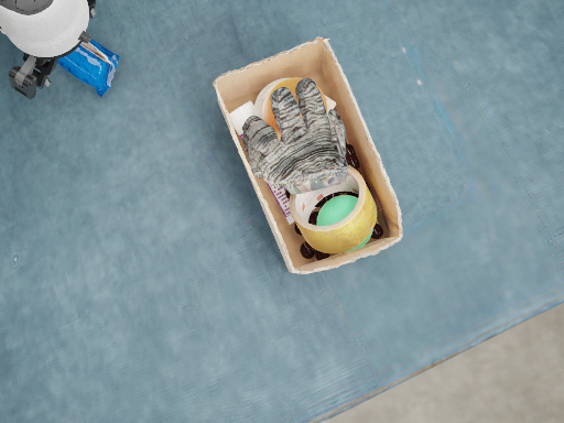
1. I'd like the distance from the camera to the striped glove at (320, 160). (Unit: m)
1.65 m
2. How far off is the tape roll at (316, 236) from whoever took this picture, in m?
1.65 m
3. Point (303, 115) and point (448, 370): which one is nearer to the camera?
point (303, 115)
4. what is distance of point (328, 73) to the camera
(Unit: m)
1.70 m
